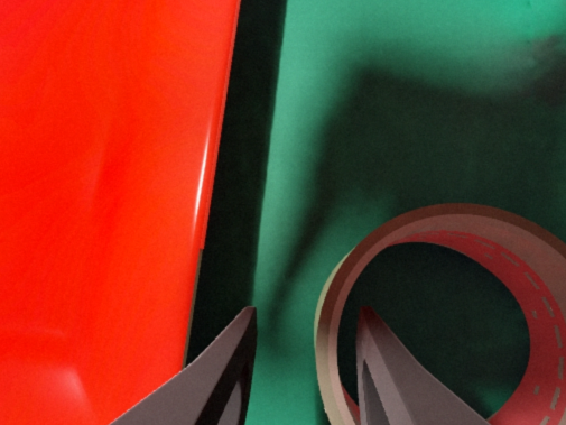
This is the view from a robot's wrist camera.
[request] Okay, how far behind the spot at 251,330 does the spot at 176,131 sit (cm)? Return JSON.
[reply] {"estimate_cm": 4.2}
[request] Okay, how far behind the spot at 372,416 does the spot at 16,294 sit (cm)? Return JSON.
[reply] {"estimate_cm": 5.9}
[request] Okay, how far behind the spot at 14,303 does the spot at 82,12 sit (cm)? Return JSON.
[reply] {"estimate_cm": 2.6}
